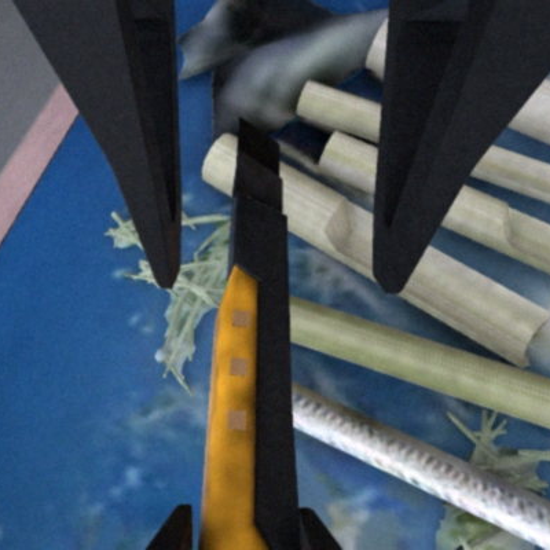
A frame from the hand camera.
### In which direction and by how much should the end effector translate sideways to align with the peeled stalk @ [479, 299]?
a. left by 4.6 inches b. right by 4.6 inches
b

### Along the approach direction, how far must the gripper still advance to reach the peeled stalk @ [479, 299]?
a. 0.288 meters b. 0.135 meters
b

